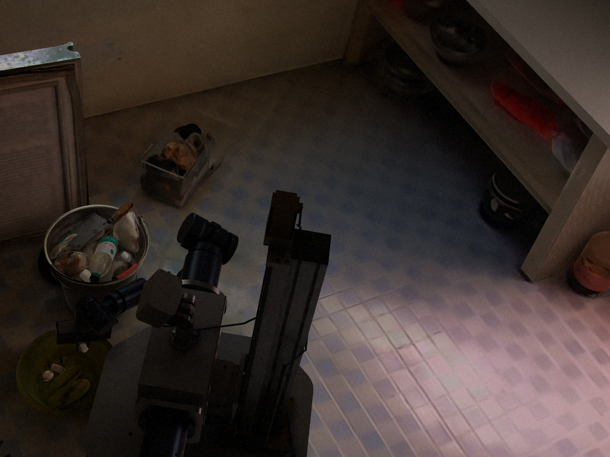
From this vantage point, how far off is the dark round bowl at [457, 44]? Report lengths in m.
~3.78 meters
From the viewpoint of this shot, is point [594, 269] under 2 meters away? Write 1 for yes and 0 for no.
0
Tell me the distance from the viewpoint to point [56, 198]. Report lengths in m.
~3.05 meters
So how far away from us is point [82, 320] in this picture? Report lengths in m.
~2.62 meters
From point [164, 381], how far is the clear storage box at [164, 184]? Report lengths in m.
~1.37 meters
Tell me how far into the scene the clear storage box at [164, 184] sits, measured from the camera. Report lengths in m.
~3.38 meters
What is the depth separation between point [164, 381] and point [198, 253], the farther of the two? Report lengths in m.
~0.32 meters
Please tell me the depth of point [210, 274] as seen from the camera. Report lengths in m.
~2.42 meters
